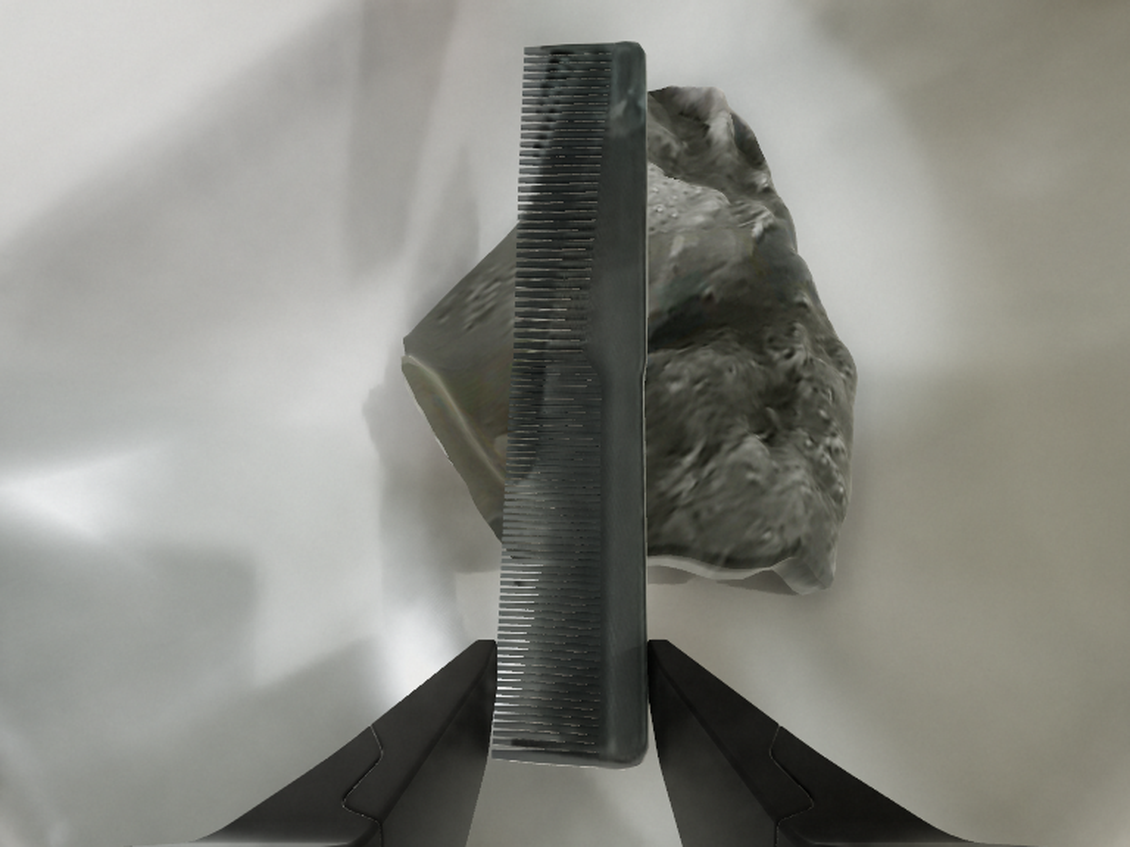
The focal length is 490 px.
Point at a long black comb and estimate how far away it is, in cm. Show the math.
Pixel: (587, 283)
Endpoints: (569, 765), (600, 42)
Apparent size = √((600 - 569)² + (765 - 42)²) = 724 px
Physical size ≈ 17.2 cm
Distance from the camera = focal length · physical size / apparent size = 490 · 17.2 / 724 = 11.6 cm
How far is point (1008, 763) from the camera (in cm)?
11.4
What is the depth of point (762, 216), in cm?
19.1
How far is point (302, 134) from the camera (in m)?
0.117
